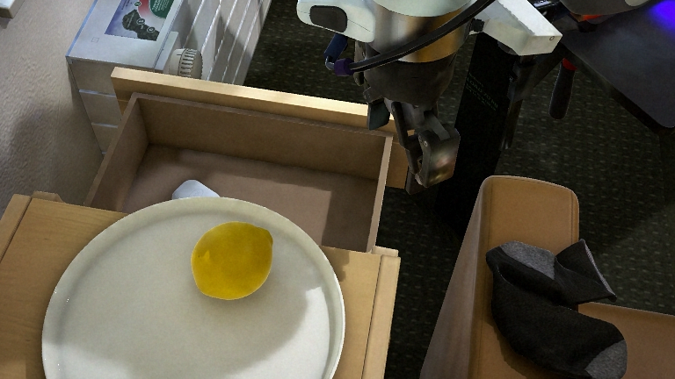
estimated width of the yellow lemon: 0.071 m
